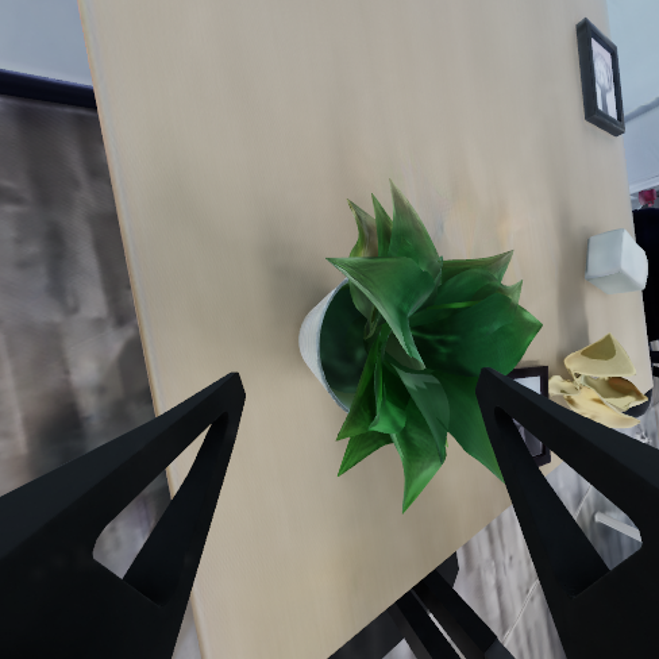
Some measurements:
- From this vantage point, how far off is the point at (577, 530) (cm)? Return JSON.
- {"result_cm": 7.2}
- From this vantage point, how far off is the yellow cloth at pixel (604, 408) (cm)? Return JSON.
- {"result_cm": 37.8}
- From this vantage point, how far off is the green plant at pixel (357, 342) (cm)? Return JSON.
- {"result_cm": 20.6}
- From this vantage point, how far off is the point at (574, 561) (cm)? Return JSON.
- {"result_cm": 6.8}
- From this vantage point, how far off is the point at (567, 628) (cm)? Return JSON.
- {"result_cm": 6.5}
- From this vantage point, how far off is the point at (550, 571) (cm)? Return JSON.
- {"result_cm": 6.9}
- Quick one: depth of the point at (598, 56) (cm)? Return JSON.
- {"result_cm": 49.1}
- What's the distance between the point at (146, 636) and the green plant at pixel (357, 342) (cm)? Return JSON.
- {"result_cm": 16.2}
